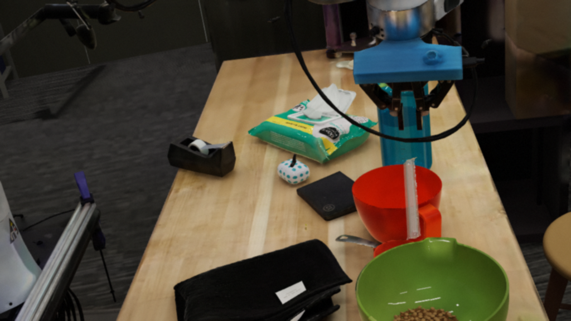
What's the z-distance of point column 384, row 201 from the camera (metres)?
roughly 1.20 meters
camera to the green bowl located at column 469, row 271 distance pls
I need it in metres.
roughly 0.95 meters
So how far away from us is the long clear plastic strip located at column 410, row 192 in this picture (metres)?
roughly 1.07 meters
